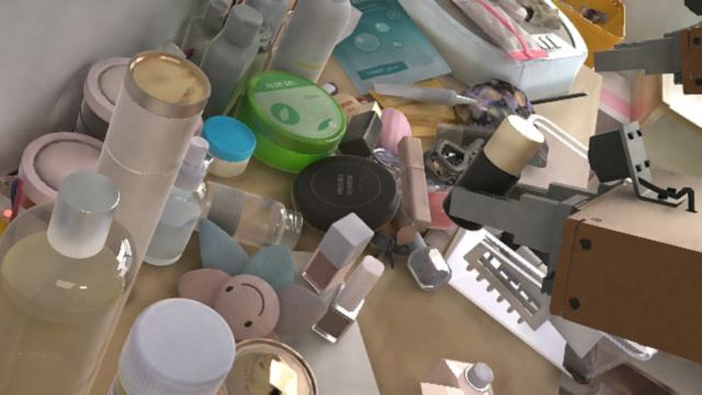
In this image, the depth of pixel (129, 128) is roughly 39 cm.
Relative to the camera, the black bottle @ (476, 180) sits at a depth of 40 cm.
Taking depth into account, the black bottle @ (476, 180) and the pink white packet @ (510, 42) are 57 cm apart.
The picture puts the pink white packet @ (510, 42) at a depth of 92 cm.
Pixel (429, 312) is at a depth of 63 cm.
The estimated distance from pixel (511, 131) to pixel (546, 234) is 6 cm.
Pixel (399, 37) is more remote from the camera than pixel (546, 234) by 51 cm.
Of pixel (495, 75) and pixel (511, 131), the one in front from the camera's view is pixel (511, 131).
